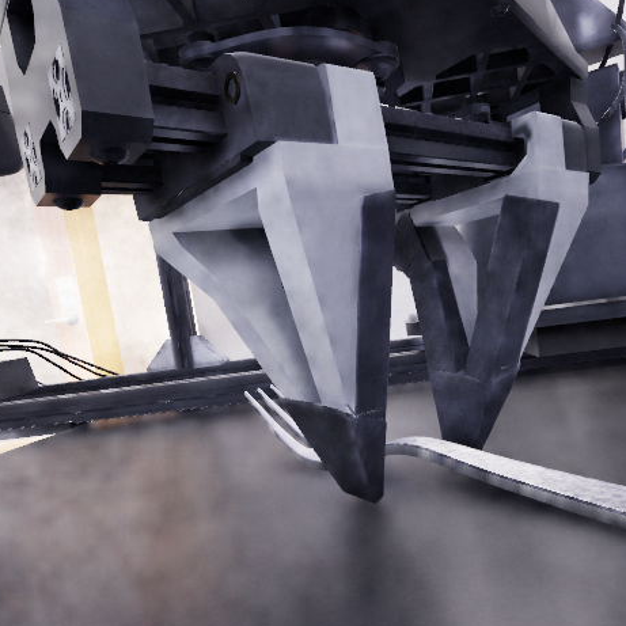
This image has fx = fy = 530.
### Compare the depth of the spot at pixel (390, 403) and the spot at pixel (360, 75). Which is farther? Format: JSON
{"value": "spot at pixel (390, 403)"}

### Please report the distance between the lens and the spot at pixel (139, 581). (in metres) Format: JSON
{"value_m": 0.103}

### What's the depth to the spot at pixel (99, 22)? (in metres) Format: JSON
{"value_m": 0.082}

### Is the spot at pixel (162, 155) less than 0.05 m out from the lens? Format: JSON
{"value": false}

### Is the spot at pixel (266, 446) in excess of 0.5 m from the lens? Format: JSON
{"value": false}

### Camera distance of the spot at pixel (488, 473)? (in metres) Format: JSON
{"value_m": 0.115}

